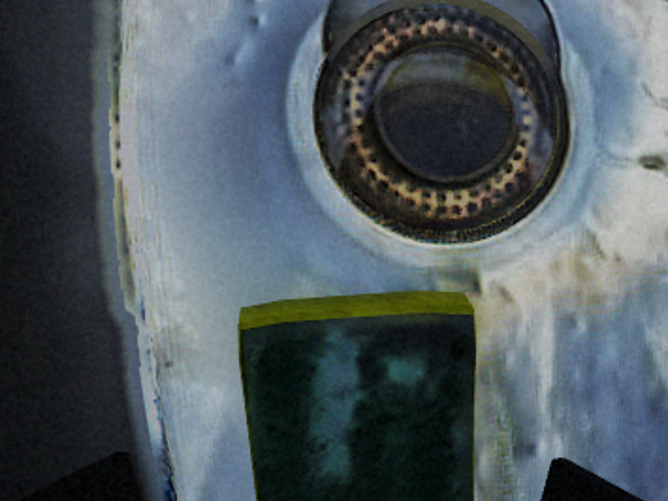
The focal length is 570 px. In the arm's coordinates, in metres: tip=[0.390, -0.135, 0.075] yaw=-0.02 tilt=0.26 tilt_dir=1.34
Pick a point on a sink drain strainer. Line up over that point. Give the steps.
Sink drain strainer: at (396, 125)
Spot straight below the gripper: (330, 384)
Gap right in the image ≈ 0.022 m
Gap up in the image ≈ 0.086 m
Image right, in the arm's axes = (cos(yaw), sin(yaw)) = (cos(-0.02), sin(-0.02)) = (1.000, -0.020)
Image up, in the arm's axes = (-sin(yaw), cos(yaw)) = (0.020, 1.000)
Move = gap right * image right + gap up * image up = 0.022 * (1.000, -0.020) + 0.086 * (0.020, 1.000) = (0.024, 0.086) m
Target = tip + move = (0.390, -0.135) + (0.024, 0.086) = (0.414, -0.049) m
Distance to move = sqrt(0.024^2 + 0.086^2) = 0.089 m
Lined up before the move (within 0.02 m)? 0.089 >= 0.02, so no
